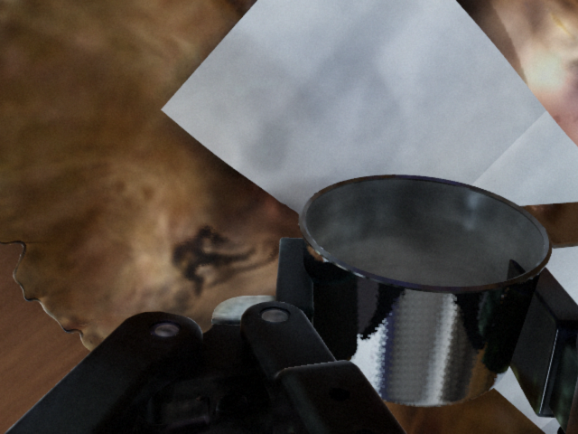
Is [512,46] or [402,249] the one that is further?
[512,46]

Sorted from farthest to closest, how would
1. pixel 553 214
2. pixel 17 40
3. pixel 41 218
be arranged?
pixel 41 218
pixel 17 40
pixel 553 214

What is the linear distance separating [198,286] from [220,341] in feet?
0.276

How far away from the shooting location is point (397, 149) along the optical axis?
0.711 feet

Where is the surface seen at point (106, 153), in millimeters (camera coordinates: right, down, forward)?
(-54, -19, 209)

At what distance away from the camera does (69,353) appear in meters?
0.270

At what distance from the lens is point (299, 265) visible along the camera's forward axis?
0.493 feet

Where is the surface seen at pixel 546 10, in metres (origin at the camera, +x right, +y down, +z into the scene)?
(0.074, -0.059, 0.203)

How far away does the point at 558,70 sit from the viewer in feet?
0.719

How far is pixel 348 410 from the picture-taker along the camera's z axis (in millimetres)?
92

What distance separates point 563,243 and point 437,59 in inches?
3.20

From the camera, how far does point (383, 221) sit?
17.4cm

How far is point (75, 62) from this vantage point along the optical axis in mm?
194

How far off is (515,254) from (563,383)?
3.5cm

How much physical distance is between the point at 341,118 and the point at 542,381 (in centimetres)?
10.0

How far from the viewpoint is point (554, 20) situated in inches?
8.07

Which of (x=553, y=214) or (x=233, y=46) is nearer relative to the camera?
(x=553, y=214)

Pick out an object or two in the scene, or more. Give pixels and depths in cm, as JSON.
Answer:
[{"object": "silver measuring utensil", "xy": [451, 321], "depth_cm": 13.0}]
